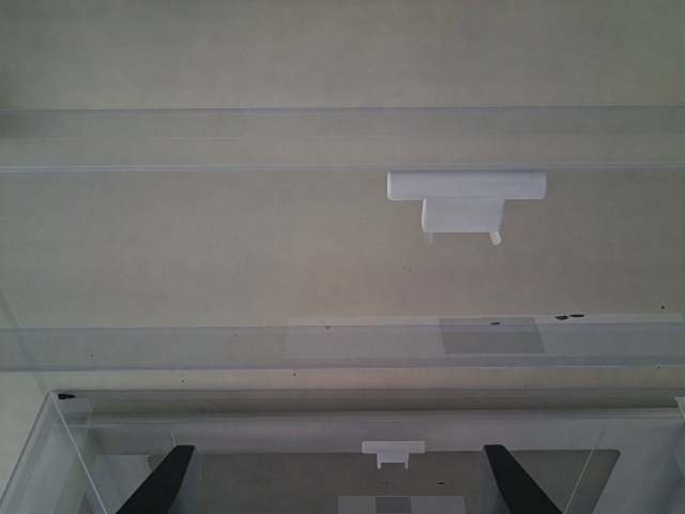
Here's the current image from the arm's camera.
**Please estimate how far the surface at column 485, row 30 lies ahead of the gripper tips along its pointing axis.
[1] 84 millimeters
[2] 174 millimeters
[3] 121 millimeters
[4] 251 millimeters**
3

**Please estimate how far the surface at column 116, row 47 lies ahead of the gripper tips along its pointing axis.
[1] 250 millimeters
[2] 121 millimeters
[3] 58 millimeters**
2

**Please estimate how far the surface at column 617, row 56 lies ahead of the gripper tips along its pointing axis.
[1] 123 millimeters
[2] 75 millimeters
[3] 203 millimeters**
1

